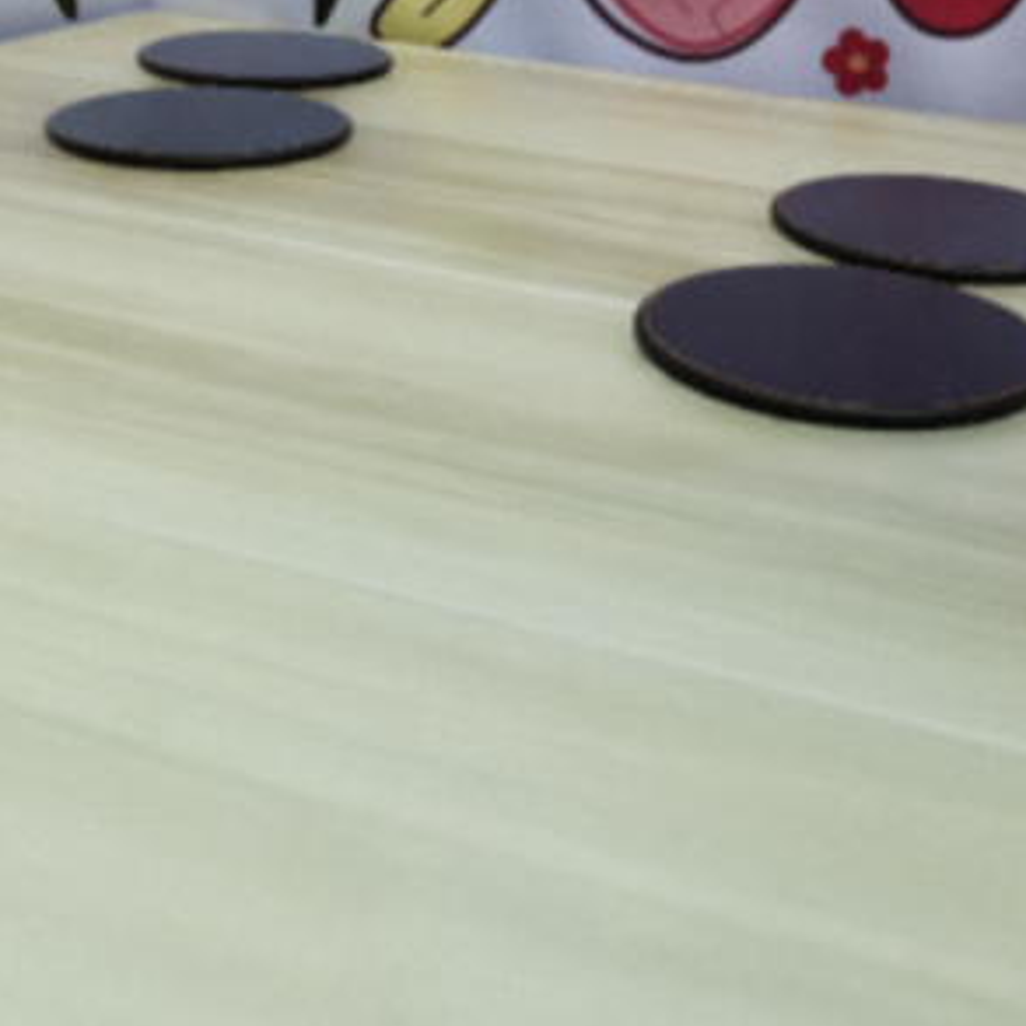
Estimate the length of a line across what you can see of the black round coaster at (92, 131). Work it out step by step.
Real size ≈ 10.9 cm
Edges: (46, 129), (353, 129)
Size in pixels = 353 − 46 = 307 px
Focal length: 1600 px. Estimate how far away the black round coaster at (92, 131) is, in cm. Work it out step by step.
Distance = focal length × real size ÷ size in pixels = 1600 × 10.9 ÷ 307 = 56.8 cm
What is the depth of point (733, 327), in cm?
42.1
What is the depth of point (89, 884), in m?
0.22
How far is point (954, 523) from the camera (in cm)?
33.7
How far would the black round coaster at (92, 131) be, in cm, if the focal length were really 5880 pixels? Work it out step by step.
Distance = focal length × real size ÷ size in pixels = 5880 × 10.9 ÷ 307 = 208.8 cm
